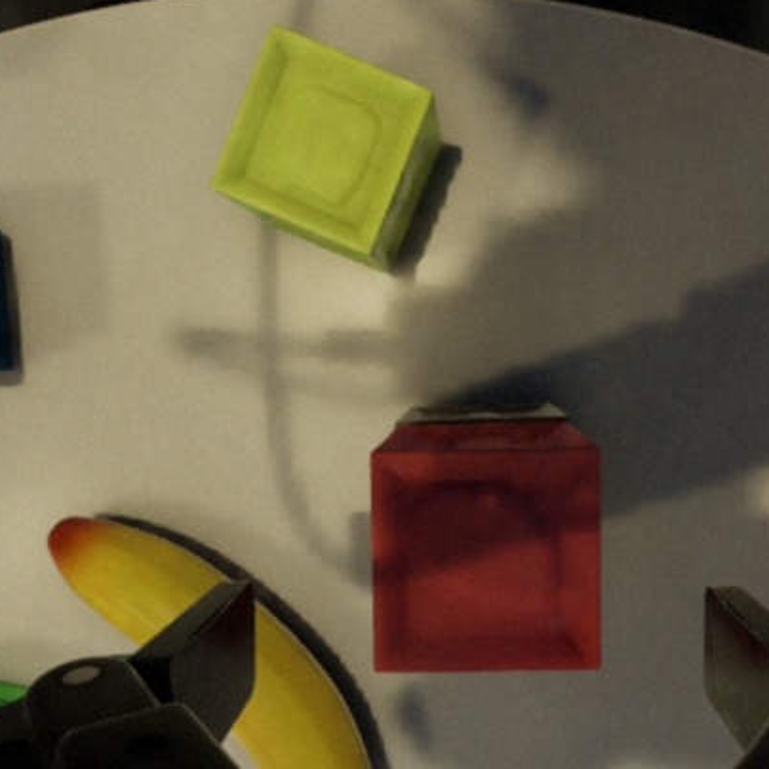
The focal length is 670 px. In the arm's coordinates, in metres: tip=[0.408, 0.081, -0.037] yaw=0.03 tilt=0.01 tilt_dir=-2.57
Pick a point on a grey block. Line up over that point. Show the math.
Grey block: at (446, 412)
Spot straight below the gripper: (479, 579)
Offset right in the picture ≈ -0.013 m
Offset up in the picture ≈ 0.030 m
Picture right, in the arm's axes = (cos(yaw), sin(yaw)) = (cos(0.03), sin(0.03)) = (1.000, 0.030)
Picture up, in the arm's axes = (-sin(yaw), cos(yaw)) = (-0.030, 1.000)
Move = offset right · picture right + offset up · picture up = -0.013 · (1.000, 0.030) + 0.030 · (-0.030, 1.000) = (-0.014, 0.030) m
Goal = tip + move = (0.408, 0.081) + (-0.014, 0.030) = (0.394, 0.111) m
Length of the move = √((-0.014)² + 0.030²) = 0.033 m
Already lined up (within 0.02 m)? 0.033 ≥ 0.02, so no
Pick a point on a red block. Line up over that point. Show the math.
Red block: at (448, 575)
Spot straight below the gripper: (479, 579)
Offset right in the picture ≈ -0.007 m
Offset up in the picture ≈ 0.001 m
Picture right, in the arm's axes = (cos(yaw), sin(yaw)) = (cos(0.03), sin(0.03)) = (1.000, 0.030)
Picture up, in the arm's axes = (-sin(yaw), cos(yaw)) = (-0.030, 1.000)
Move = offset right · picture right + offset up · picture up = -0.007 · (1.000, 0.030) + 0.001 · (-0.030, 1.000) = (-0.007, 0.001) m
Goal = tip + move = (0.408, 0.081) + (-0.007, 0.001) = (0.401, 0.082) m
Length of the move = √((-0.007)² + 0.001²) = 0.007 m
Already lined up (within 0.02 m)? 0.007 < 0.02, so yes
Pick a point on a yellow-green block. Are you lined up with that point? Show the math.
Yellow-green block: at (364, 179)
Spot straight below the gripper: (479, 579)
Offset right in the picture ≈ -0.036 m
Offset up in the picture ≈ 0.107 m
Picture right, in the arm's axes = (cos(yaw), sin(yaw)) = (cos(0.03), sin(0.03)) = (1.000, 0.030)
Picture up, in the arm's axes = (-sin(yaw), cos(yaw)) = (-0.030, 1.000)
Move = offset right · picture right + offset up · picture up = -0.036 · (1.000, 0.030) + 0.107 · (-0.030, 1.000) = (-0.039, 0.106) m
Goal = tip + move = (0.408, 0.081) + (-0.039, 0.106) = (0.369, 0.187) m
Length of the move = √((-0.039)² + 0.106²) = 0.113 m
Lined up (within 0.02 m)? 0.113 ≥ 0.02, so no
